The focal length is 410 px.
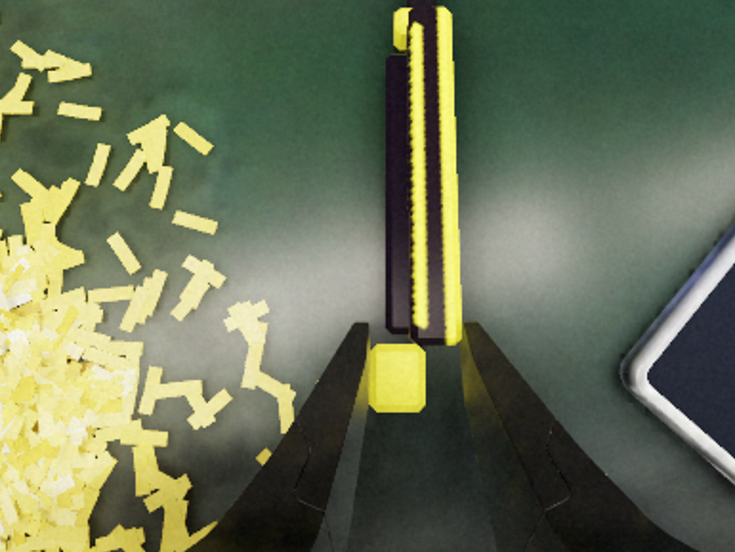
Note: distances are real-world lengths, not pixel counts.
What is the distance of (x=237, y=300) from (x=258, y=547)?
0.277 ft

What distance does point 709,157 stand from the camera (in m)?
0.130

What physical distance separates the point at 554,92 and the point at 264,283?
116 mm

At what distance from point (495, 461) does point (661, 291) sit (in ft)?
0.281

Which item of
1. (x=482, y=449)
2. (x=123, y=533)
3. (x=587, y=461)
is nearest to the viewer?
(x=587, y=461)

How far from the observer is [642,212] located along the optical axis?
130 millimetres

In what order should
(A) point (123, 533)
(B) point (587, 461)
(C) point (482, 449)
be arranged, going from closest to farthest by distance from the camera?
(B) point (587, 461) < (C) point (482, 449) < (A) point (123, 533)

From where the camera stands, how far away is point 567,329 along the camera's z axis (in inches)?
5.08

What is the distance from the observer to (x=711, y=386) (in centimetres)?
11.6

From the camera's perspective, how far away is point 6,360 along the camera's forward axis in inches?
5.24

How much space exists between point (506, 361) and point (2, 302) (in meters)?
0.151

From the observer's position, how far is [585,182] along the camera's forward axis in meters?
0.132

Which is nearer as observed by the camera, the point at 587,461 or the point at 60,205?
the point at 587,461

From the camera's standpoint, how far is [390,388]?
0.112 meters

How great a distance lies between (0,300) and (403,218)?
0.418 feet

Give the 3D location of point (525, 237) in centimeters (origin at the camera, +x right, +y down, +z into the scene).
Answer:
(5.2, -1.3, 13.2)

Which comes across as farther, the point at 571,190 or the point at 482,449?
the point at 571,190

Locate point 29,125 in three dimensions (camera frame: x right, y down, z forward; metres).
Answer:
(-0.113, -0.052, 0.144)

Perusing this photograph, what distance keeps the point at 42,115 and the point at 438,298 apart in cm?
14.6

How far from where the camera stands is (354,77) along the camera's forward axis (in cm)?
13.9

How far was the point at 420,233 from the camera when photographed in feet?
0.376

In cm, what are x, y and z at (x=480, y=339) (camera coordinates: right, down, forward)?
(2.8, 1.5, 10.2)

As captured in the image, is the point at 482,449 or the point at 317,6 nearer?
the point at 482,449
